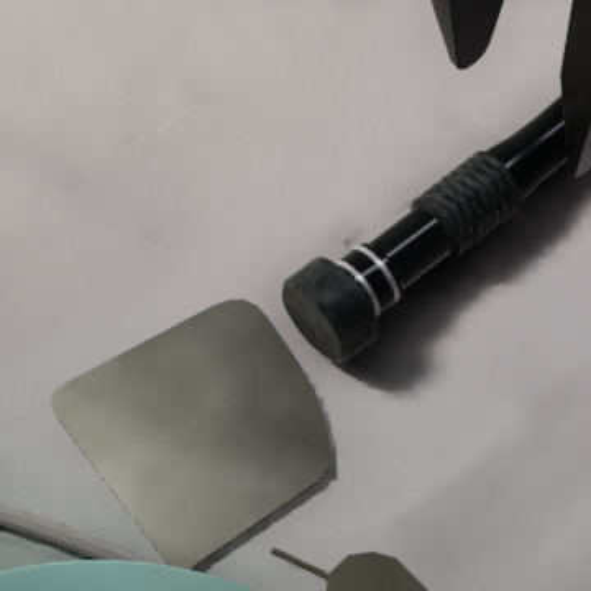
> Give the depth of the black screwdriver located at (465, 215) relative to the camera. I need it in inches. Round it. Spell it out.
Twenty-one inches.
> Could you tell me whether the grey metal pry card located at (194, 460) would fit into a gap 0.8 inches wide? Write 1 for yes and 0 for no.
0
